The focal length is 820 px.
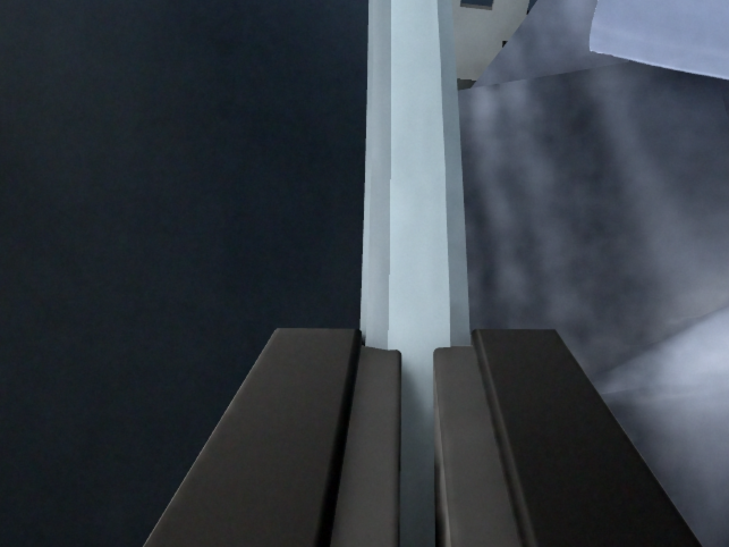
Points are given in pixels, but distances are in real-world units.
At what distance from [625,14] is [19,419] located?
0.135 meters

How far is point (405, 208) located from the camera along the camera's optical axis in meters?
0.066

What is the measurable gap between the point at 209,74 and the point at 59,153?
0.041 m

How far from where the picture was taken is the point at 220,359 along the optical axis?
0.562ft

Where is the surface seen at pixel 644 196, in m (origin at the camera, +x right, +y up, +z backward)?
(0.050, 0.014, -0.141)

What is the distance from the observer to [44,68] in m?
0.207

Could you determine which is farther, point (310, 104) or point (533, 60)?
point (310, 104)

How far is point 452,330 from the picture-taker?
6.1 cm

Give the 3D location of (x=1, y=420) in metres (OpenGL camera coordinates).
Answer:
(-0.069, -0.028, -0.163)

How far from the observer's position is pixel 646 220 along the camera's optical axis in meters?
0.139

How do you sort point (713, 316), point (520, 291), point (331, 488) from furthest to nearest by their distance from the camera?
1. point (520, 291)
2. point (713, 316)
3. point (331, 488)

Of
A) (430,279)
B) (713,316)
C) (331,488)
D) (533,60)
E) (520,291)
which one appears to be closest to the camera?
(331,488)

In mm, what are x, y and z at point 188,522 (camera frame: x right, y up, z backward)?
(-8, -11, -36)

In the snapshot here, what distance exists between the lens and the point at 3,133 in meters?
0.197

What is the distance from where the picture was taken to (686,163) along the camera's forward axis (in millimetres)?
140

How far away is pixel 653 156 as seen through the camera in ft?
0.470

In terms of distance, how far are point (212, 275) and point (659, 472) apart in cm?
11.0

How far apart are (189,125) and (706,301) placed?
0.422 ft

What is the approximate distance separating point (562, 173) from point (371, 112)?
0.277 ft

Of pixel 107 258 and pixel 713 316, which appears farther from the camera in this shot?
pixel 107 258

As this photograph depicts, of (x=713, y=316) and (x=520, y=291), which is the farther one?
(x=520, y=291)

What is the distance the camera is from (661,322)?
0.127 metres

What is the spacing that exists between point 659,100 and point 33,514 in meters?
0.137
